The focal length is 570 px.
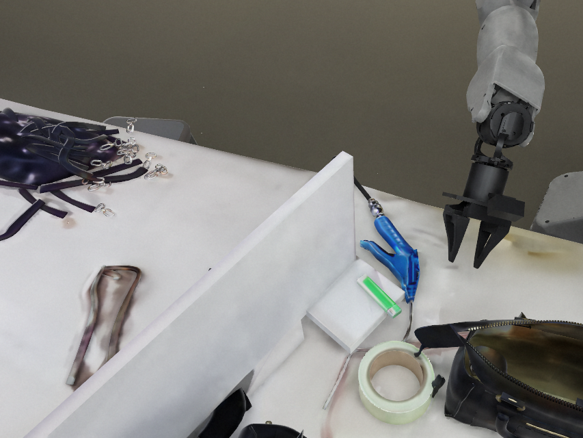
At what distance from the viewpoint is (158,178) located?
1234mm

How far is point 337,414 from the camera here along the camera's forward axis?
87.3cm

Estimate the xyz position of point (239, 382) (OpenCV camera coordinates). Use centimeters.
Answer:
(-7.7, 24.2, 85.2)

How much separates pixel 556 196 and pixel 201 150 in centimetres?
96.5

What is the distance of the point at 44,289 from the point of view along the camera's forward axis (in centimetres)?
108.5

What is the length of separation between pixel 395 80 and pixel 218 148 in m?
0.831

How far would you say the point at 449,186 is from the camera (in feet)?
6.833

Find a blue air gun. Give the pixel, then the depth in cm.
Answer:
(398, 263), 100.2 cm

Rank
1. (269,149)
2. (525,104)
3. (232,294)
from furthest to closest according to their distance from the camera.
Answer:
(269,149) → (525,104) → (232,294)

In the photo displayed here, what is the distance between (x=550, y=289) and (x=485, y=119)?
0.328 metres

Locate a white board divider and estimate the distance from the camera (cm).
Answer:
(256, 278), 73.8 cm

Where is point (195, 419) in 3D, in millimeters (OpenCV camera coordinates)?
(-134, 281, 806)

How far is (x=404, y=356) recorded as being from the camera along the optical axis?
0.877 metres

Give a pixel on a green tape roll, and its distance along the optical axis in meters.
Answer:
(402,415), 0.819 meters

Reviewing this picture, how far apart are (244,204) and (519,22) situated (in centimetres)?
60.9

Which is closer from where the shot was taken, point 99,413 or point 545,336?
point 99,413

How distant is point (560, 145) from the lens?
7.031 feet

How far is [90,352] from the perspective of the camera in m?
0.992

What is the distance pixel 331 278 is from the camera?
919 mm

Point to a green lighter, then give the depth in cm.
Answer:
[383, 304], 88.4 cm

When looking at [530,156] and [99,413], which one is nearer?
[99,413]
